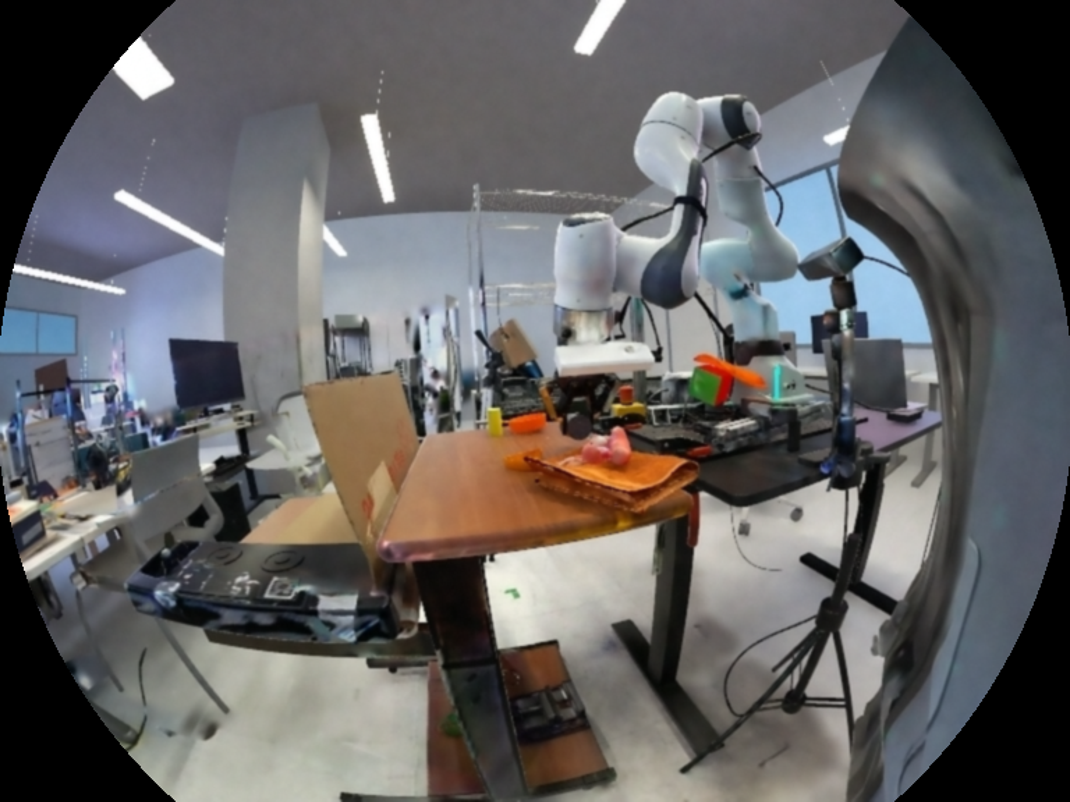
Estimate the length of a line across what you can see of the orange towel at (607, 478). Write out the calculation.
Actual span ≈ 18.7 cm
Endpoints: (533, 469), (681, 488)
Apparent span = √((681 − 533)² + (488 − 469)²) = 149 px
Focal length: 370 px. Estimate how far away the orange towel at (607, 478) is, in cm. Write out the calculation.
Depth = focal length × actual span ÷ apparent span = 370 × 18.7 ÷ 149 = 46.4 cm
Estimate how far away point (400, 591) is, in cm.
40.4
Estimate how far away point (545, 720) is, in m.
0.65
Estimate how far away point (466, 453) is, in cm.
68.3
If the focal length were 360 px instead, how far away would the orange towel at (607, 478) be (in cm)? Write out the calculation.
Depth = focal length × actual span ÷ apparent span = 360 × 18.7 ÷ 149 = 45.2 cm
